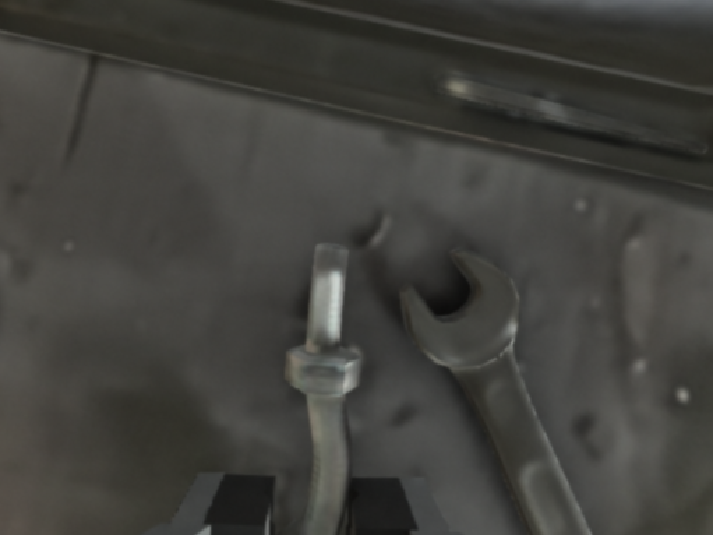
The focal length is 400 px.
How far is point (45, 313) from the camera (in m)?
0.101
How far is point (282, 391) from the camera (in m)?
0.099
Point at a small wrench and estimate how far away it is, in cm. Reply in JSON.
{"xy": [549, 500], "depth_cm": 9.2}
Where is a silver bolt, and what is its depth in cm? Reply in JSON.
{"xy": [327, 369], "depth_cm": 6.8}
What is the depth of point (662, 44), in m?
0.126
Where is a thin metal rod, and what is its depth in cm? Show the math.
Location: (490, 95)
Opposite edges: (432, 81), (707, 150)
Apparent size = √((707 - 432)² + (150 - 81)²) = 284 px
Real size ≈ 8.7 cm
Distance = focal length × real size / apparent size = 400 × 8.7 / 284 = 12.3 cm
